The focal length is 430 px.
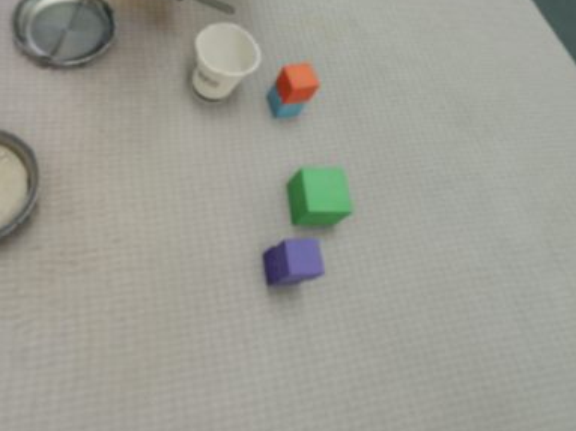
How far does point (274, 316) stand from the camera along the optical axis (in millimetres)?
488

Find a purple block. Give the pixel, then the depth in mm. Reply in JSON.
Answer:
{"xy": [304, 254], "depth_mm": 443}

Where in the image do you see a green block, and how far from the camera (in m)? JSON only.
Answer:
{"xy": [306, 189], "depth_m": 0.490}

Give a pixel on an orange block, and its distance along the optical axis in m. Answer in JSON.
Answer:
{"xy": [291, 78], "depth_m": 0.511}

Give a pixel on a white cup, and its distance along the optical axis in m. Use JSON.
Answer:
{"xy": [236, 50], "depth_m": 0.522}

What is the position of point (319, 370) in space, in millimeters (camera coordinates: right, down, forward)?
(22, 152, 488)

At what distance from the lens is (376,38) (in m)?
0.68

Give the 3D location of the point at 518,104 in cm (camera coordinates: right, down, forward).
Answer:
(31.9, -17.2, 71.4)

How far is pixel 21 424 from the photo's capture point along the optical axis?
374 mm

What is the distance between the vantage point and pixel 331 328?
507mm

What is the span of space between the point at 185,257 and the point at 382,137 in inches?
12.36

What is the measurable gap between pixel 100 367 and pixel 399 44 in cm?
60.4

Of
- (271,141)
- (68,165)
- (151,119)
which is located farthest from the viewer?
(271,141)

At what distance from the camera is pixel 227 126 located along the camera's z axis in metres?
0.54

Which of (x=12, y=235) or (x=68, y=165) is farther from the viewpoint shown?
(x=68, y=165)

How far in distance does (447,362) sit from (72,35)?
0.59 metres

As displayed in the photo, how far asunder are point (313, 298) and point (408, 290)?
113 millimetres

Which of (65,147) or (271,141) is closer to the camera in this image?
(65,147)

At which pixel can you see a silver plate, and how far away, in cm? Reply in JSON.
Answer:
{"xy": [47, 11], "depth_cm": 50.1}

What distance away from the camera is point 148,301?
0.44 meters

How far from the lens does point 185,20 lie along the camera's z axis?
0.57 m

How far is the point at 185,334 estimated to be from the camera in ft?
1.47
